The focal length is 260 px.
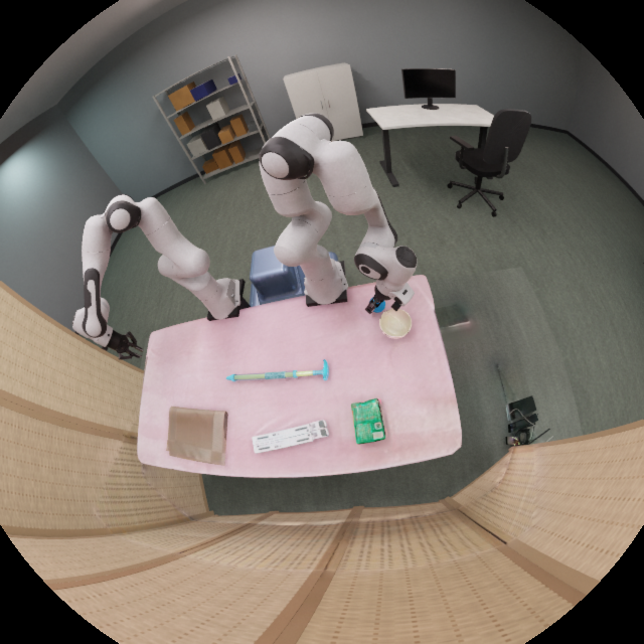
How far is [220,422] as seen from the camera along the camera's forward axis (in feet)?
3.009

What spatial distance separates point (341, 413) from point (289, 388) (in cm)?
21.7

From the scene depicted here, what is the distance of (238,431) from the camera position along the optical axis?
0.909 meters

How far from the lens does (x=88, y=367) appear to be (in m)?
1.012

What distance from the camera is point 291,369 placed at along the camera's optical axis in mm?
983

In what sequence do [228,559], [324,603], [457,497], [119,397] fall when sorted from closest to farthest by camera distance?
1. [324,603]
2. [228,559]
3. [457,497]
4. [119,397]

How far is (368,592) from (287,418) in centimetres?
64.3

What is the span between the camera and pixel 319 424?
33.52 inches

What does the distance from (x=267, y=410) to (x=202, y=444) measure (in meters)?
0.321

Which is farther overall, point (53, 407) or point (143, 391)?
point (143, 391)

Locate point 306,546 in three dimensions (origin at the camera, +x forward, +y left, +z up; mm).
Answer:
(685, 55, -793)

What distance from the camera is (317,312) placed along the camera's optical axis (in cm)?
107.7

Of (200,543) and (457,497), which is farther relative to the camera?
(457,497)

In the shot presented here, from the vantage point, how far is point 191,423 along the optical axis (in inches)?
37.06

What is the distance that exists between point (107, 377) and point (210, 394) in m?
0.782

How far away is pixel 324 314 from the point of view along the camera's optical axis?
1.065m

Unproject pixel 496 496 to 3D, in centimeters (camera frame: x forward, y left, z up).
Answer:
(75.5, -73.3, -73.3)
